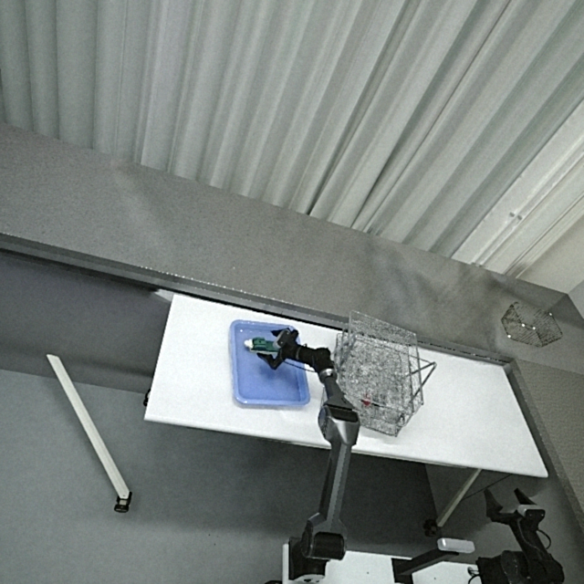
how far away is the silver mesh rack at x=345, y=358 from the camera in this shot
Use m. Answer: About 1.38m
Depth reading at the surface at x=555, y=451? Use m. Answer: About 1.57m
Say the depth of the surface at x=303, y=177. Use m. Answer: About 1.92m
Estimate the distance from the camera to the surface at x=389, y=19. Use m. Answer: About 1.47m
